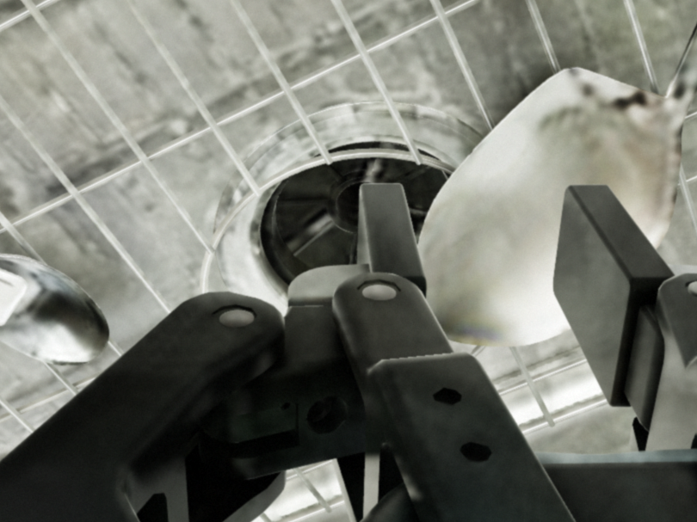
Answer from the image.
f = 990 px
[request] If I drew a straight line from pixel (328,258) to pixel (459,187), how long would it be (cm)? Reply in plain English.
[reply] The distance from pixel (328,258) to pixel (459,187) is 10.8 cm.
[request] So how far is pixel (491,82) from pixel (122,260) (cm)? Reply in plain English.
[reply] Pixel (491,82) and pixel (122,260) are 15.7 cm apart.
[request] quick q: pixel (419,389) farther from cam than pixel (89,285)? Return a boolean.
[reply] False
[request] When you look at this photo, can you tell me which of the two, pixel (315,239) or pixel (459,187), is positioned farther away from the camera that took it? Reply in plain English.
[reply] Of pixel (315,239) and pixel (459,187), the more remote from the camera is pixel (315,239).
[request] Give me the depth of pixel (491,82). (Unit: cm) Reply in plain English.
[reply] From the viewpoint of this photo, pixel (491,82) is 35.7 cm away.
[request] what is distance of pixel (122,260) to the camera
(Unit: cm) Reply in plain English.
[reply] The camera sees pixel (122,260) at a depth of 38.7 cm.
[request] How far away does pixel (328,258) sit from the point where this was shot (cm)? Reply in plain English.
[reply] The range from the camera to pixel (328,258) is 42.8 cm.
